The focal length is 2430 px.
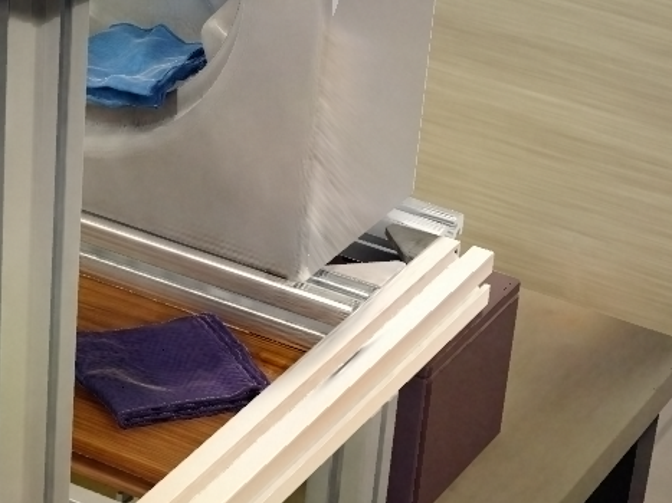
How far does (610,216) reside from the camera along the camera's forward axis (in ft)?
5.924

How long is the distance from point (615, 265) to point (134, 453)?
0.556 metres

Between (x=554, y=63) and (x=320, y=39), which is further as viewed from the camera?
(x=554, y=63)

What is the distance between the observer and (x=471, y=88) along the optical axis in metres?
1.820

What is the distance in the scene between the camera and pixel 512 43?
1789 mm

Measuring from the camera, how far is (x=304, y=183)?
4.792 ft

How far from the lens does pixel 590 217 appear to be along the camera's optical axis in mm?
1814

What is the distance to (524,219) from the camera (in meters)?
1.843

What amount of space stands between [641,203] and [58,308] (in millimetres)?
809

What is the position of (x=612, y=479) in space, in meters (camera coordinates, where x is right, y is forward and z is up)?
(0.212, 1.865, -0.175)

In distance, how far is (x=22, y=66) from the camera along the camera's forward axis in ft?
3.235

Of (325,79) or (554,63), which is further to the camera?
(554,63)

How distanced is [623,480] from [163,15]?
53.2 centimetres

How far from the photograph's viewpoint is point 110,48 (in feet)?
5.193

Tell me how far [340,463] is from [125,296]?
17.8 cm

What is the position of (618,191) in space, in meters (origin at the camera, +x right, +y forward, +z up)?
(0.208, 1.795, 0.044)

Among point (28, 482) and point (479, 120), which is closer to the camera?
point (28, 482)
